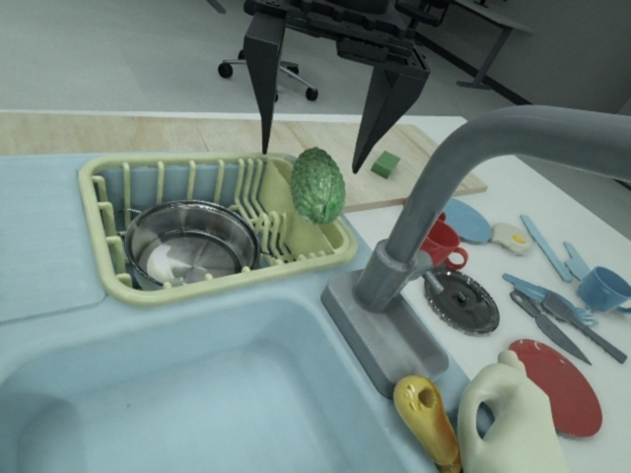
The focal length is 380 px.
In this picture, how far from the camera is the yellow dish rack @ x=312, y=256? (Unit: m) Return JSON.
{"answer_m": 0.283}
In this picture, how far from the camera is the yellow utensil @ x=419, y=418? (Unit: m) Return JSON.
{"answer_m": 0.194}
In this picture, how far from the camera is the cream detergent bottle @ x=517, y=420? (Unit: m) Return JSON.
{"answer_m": 0.206}
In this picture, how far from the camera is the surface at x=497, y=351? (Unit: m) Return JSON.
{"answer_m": 0.419}
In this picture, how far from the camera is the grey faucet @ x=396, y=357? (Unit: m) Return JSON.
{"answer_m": 0.224}
